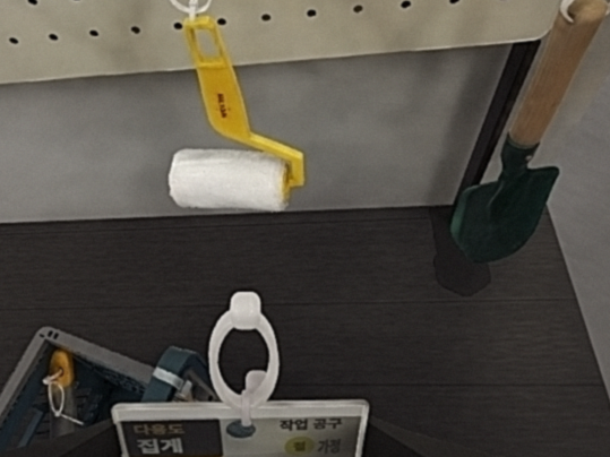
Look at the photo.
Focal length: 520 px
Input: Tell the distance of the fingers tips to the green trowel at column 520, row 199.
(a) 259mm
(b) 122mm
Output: a
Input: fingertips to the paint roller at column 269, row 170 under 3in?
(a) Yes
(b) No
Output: b
